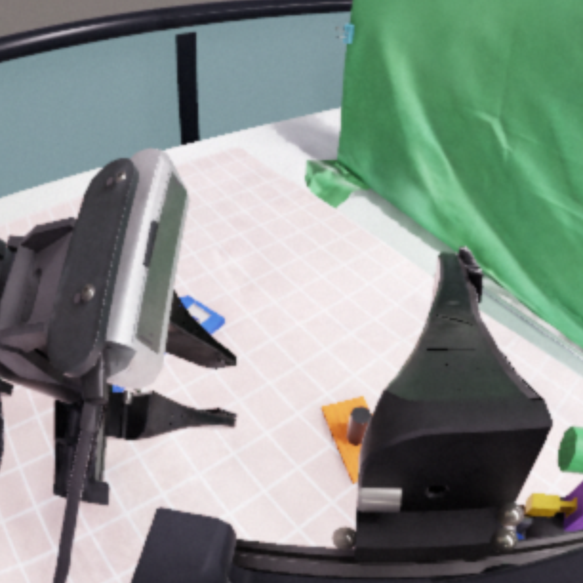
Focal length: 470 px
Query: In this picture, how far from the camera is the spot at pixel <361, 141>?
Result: Roughly 75.1 centimetres.
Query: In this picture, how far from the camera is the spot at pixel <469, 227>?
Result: Roughly 60.0 centimetres.
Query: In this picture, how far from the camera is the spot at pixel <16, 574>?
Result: Roughly 32.4 centimetres.
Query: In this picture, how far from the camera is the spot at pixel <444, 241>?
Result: Roughly 67.0 centimetres.
